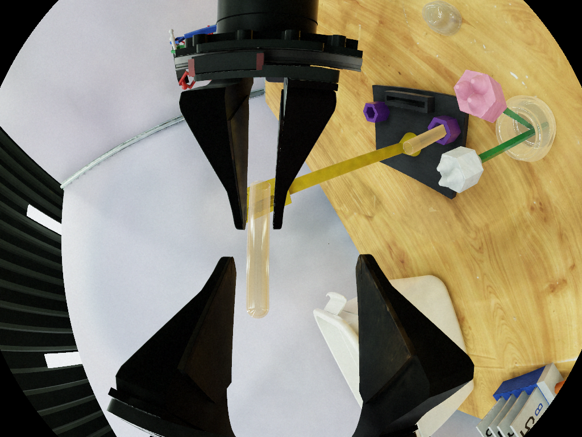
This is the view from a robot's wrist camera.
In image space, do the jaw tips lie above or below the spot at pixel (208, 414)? In the frame, the jaw tips are above the spot at pixel (208, 414).
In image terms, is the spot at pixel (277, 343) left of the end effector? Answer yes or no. Yes
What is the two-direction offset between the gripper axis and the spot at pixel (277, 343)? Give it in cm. The in-plane displacement from the gripper axis to the spot at pixel (277, 343) amounts to 3.6 cm to the left and 38.2 cm down.
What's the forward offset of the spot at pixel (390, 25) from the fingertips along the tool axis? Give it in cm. About 17.3 cm, forward only.
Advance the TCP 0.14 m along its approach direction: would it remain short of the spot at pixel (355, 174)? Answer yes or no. Yes
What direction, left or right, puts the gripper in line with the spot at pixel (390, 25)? From what I can see, right.
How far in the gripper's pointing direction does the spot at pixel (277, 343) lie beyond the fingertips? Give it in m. About 0.208 m, forward only.
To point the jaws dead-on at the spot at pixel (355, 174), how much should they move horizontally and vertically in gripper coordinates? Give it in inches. The gripper should go 5.0 in to the right and 0.7 in down.
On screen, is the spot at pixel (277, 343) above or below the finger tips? In the shot, the spot at pixel (277, 343) is below the finger tips.
